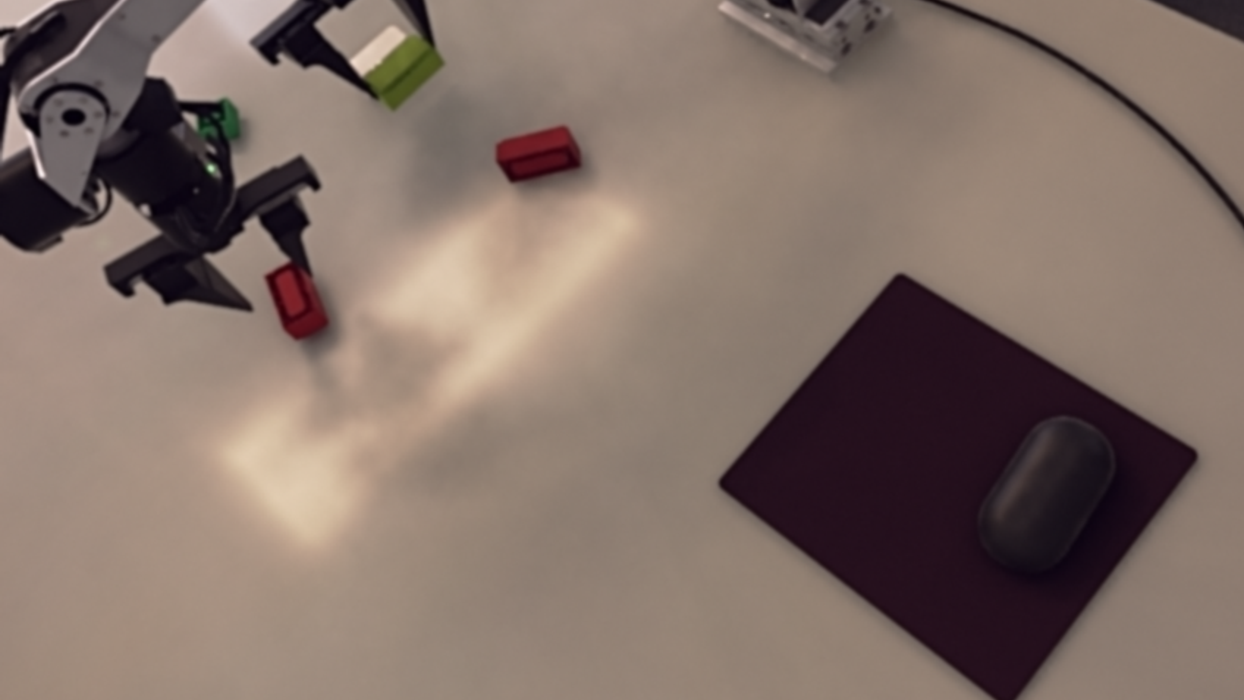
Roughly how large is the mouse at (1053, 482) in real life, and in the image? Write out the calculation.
Real span ≈ 10.4 cm
Endpoints: (1002, 561), (1091, 427)
Span in the image = √((1091 − 1002)² + (561 − 427)²) = 161 px
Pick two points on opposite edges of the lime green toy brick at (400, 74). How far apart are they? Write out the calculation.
Real span ≈ 6.5 cm
Endpoints: (377, 96), (432, 45)
Span in the image = √((432 − 377)² + (96 − 45)²) = 75 px
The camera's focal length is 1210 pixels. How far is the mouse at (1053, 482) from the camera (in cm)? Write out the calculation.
Depth = focal length × real span / span in the image = 1210 × 10.4 / 161 = 78.2 cm
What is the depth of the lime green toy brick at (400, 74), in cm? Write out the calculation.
Depth = focal length × real span / span in the image = 1210 × 6.5 / 75 = 104.9 cm
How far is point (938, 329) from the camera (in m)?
0.864
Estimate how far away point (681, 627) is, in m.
0.811
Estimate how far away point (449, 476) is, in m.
0.905
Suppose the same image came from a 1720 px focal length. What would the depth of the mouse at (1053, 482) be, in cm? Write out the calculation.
Depth = focal length × real span / span in the image = 1720 × 10.4 / 161 = 111.1 cm
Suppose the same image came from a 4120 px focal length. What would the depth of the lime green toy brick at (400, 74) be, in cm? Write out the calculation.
Depth = focal length × real span / span in the image = 4120 × 6.5 / 75 = 357.1 cm
